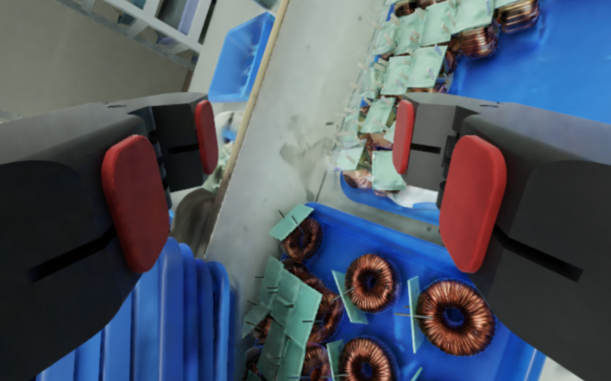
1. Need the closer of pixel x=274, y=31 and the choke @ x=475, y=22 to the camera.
The choke @ x=475, y=22.
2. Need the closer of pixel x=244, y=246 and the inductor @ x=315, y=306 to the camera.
The inductor @ x=315, y=306.
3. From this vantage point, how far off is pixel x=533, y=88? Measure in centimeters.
21.7 centimeters.
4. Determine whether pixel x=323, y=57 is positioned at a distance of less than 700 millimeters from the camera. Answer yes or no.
Yes.
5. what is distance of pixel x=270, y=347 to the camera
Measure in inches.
11.2 inches.
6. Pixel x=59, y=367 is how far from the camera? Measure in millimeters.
136 millimeters.
